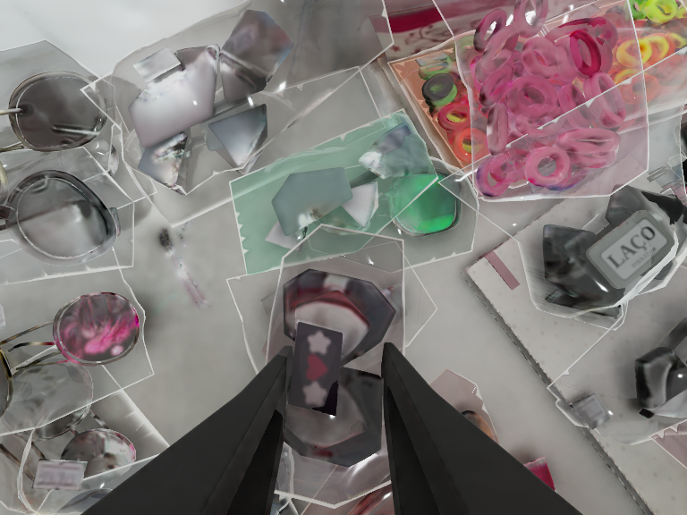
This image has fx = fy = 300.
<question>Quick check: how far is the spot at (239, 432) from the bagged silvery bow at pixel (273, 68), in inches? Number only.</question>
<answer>6.1</answer>
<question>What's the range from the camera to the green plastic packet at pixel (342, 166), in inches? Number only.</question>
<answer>6.4</answer>
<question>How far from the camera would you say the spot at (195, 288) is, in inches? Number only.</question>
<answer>7.6</answer>
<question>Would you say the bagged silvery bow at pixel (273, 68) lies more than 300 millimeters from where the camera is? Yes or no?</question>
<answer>no</answer>
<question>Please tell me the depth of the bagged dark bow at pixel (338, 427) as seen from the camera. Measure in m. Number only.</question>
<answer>0.096</answer>
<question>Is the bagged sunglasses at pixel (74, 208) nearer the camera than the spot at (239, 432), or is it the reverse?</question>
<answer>spot at (239, 432)</answer>
